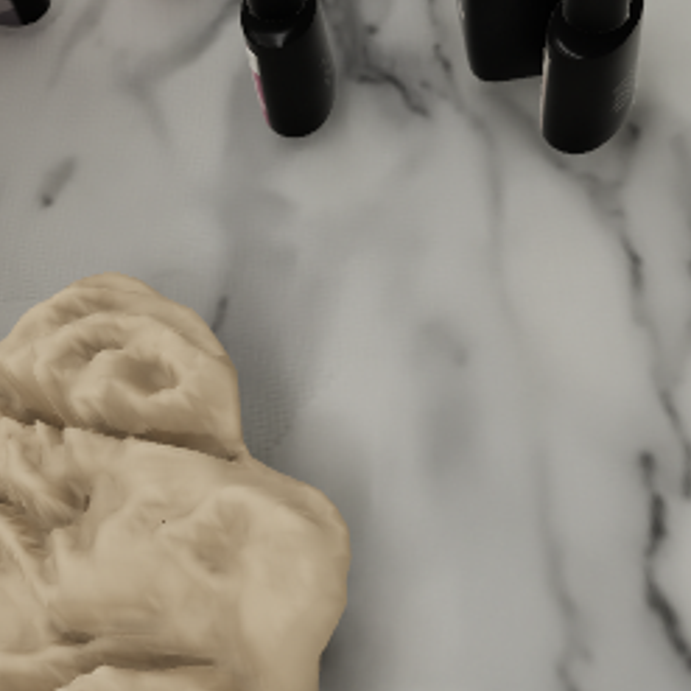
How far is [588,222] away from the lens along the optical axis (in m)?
0.273

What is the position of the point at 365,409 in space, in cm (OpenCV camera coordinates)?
(0.4, 1.5, 25.5)

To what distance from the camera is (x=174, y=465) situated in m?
0.192

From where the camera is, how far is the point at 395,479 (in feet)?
0.808

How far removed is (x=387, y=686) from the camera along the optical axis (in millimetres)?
225

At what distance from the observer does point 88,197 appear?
0.977 ft

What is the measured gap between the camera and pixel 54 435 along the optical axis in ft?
0.664

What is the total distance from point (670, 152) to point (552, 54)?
0.150ft

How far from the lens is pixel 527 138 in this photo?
0.946 ft

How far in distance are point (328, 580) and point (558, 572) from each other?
64 mm

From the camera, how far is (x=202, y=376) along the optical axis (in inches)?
7.91

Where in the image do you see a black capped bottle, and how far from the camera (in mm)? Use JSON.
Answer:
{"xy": [586, 102], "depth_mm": 265}

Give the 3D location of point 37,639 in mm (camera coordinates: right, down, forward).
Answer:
(-55, 52, 200)

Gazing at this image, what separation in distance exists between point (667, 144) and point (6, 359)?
0.177 m
